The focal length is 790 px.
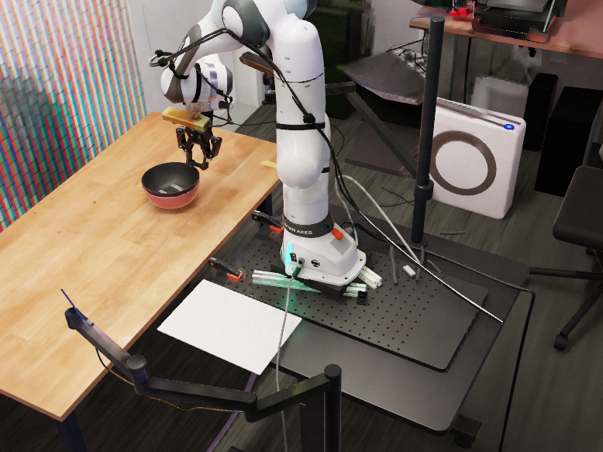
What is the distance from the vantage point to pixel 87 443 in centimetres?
255.4

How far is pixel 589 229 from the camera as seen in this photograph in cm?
263.7

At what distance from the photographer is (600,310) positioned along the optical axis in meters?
2.992

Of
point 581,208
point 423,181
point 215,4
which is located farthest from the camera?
point 581,208

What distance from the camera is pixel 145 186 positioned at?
231.7 cm

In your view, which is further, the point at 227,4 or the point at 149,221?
the point at 149,221

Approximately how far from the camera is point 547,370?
276.8cm

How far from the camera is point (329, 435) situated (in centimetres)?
152.0

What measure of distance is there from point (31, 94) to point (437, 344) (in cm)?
155.8

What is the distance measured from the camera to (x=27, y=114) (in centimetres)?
255.9

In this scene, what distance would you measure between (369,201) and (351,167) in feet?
0.922

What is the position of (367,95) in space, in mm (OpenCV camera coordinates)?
(332, -654, 3996)

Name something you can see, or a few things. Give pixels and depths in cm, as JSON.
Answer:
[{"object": "light red bowl", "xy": [191, 196], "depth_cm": 228.4}]

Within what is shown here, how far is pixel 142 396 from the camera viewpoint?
2.706 metres

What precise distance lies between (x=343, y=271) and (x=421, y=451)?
86.0 cm

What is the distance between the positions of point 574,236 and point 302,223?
1.157 meters

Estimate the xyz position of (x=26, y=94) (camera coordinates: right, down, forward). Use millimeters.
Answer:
(-889, -424, 2536)

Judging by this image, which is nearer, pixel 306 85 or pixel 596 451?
pixel 306 85
